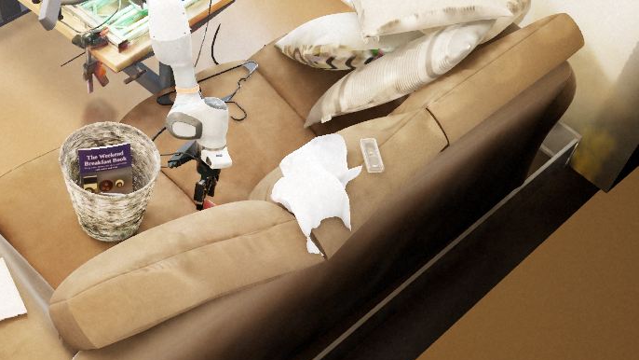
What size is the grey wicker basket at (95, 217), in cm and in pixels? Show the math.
True span ≈ 34.6 cm
Edges: (97, 122), (134, 233)
Span in the image = √((134 − 97)² + (233 − 122)²) = 117 px
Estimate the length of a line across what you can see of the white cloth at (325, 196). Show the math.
True span ≈ 27.3 cm
Edges: (294, 151), (350, 230)
Span in the image = √((350 − 294)² + (230 − 151)²) = 97 px
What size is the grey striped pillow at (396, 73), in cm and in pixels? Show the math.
True span ≈ 68.2 cm
Edges: (306, 120), (494, 24)
Span in the image = √((494 − 306)² + (120 − 24)²) = 211 px
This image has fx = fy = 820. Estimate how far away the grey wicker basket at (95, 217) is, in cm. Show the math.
Depth = focal length × true span ÷ span in the image = 820 × 34.6 ÷ 117 = 242.5 cm
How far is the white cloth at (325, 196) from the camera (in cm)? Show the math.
Depth = focal length × true span ÷ span in the image = 820 × 27.3 ÷ 97 = 230.8 cm
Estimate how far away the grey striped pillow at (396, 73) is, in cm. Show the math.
Depth = focal length × true span ÷ span in the image = 820 × 68.2 ÷ 211 = 265.0 cm
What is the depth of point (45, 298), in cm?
218.1
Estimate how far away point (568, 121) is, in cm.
335.7
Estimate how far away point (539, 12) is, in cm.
319.6
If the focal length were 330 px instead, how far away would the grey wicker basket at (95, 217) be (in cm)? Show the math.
Depth = focal length × true span ÷ span in the image = 330 × 34.6 ÷ 117 = 97.6 cm
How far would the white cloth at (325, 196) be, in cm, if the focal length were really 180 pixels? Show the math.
Depth = focal length × true span ÷ span in the image = 180 × 27.3 ÷ 97 = 50.7 cm
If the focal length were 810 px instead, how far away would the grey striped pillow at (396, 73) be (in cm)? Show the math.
Depth = focal length × true span ÷ span in the image = 810 × 68.2 ÷ 211 = 261.8 cm
